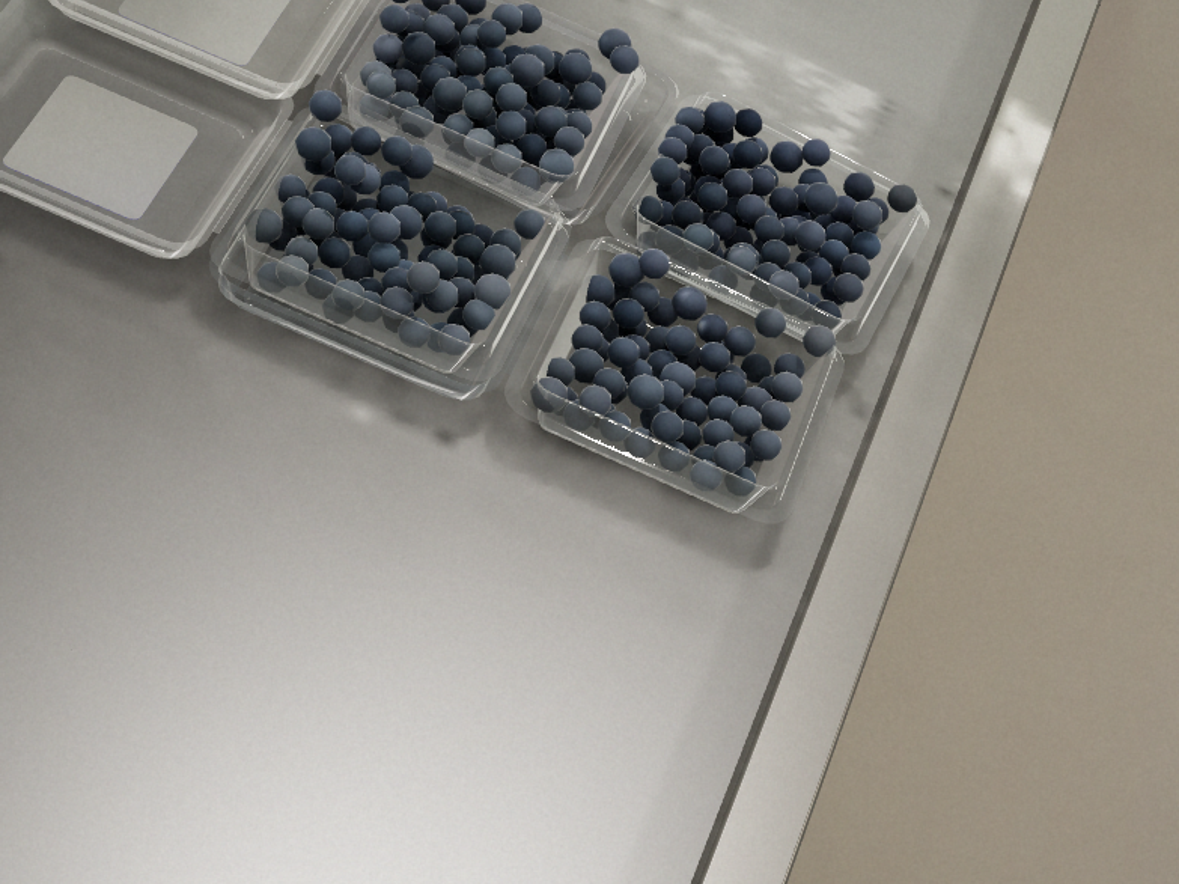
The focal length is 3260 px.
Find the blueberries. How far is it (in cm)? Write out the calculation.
Location: (813, 217)
Endpoints: (661, 142), (878, 254)
Span in the image = √((878 − 661)² + (254 − 142)²) = 244 px
Actual span ≈ 10.4 cm
Depth = focal length × actual span / span in the image = 3260 × 10.4 / 244 = 139.0 cm
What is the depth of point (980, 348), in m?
2.780
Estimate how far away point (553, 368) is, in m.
1.269
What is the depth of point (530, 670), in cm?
118.6
